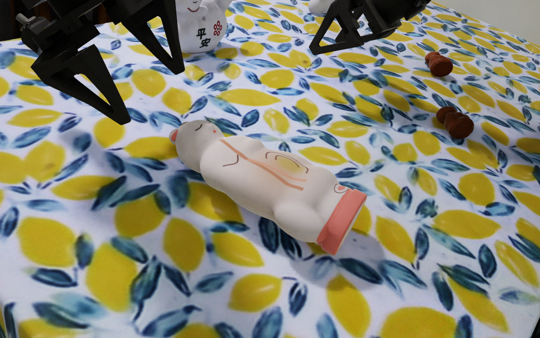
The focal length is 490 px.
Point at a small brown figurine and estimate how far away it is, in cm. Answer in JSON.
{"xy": [459, 121], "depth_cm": 67.3}
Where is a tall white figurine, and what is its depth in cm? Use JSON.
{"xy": [238, 171], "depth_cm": 44.3}
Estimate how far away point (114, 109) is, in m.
0.433
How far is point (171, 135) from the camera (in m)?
0.521
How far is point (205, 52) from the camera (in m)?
0.751
